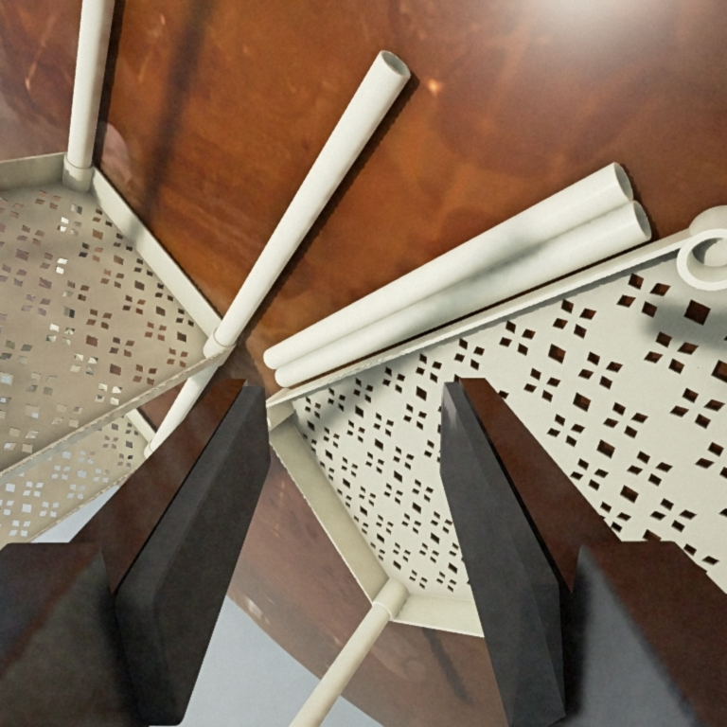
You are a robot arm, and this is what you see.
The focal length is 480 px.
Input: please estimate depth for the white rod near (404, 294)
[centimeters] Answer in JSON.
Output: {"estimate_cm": 24.4}
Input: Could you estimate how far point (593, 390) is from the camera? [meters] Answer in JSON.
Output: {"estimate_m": 0.217}
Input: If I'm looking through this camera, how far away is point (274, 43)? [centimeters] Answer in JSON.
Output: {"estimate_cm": 23.9}
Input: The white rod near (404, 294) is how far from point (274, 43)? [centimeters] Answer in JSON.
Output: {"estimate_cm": 14.1}
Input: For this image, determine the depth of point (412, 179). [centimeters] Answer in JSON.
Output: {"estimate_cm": 23.0}
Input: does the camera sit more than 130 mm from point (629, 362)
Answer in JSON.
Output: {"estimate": true}
